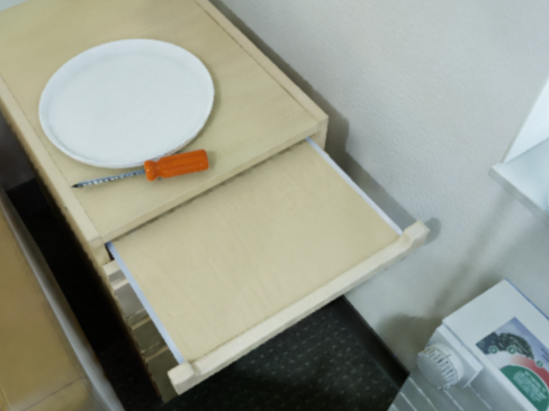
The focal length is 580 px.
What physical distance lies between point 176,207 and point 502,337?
483mm

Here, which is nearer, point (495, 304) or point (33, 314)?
point (33, 314)

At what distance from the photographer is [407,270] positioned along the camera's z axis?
3.562 feet

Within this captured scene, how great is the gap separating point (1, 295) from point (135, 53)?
0.448 metres

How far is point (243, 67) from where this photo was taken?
0.941 m

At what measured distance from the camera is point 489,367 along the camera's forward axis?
2.560 feet

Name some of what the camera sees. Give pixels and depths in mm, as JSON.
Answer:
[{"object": "white plate", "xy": [107, 126], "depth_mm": 853}, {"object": "orange screwdriver", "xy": [179, 161], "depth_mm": 786}]

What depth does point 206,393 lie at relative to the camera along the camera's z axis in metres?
1.339

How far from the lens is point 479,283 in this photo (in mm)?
924

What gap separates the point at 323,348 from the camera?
4.642ft

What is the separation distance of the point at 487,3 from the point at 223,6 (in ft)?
2.191

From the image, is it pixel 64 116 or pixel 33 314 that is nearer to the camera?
pixel 33 314

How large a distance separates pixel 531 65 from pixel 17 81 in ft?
2.413

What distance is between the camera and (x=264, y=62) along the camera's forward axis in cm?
94.5

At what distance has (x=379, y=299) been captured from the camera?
4.052 feet

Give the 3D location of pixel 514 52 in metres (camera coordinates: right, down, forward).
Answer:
(0.263, -0.168, 0.684)

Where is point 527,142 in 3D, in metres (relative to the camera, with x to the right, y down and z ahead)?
(0.314, -0.078, 0.766)

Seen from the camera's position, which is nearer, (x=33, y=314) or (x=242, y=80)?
(x=33, y=314)
